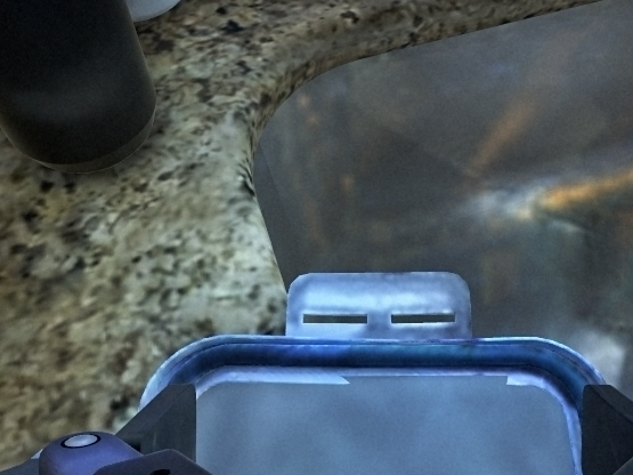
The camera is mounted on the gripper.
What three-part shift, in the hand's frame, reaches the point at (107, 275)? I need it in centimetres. 11.7 to the left / 2.0 up / 12.7 forward
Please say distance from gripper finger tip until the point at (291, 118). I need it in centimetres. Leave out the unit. 31.1
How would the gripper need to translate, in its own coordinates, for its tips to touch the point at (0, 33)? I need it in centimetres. 13.7 to the left / 11.3 up / 8.4 forward
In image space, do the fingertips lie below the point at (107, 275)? yes
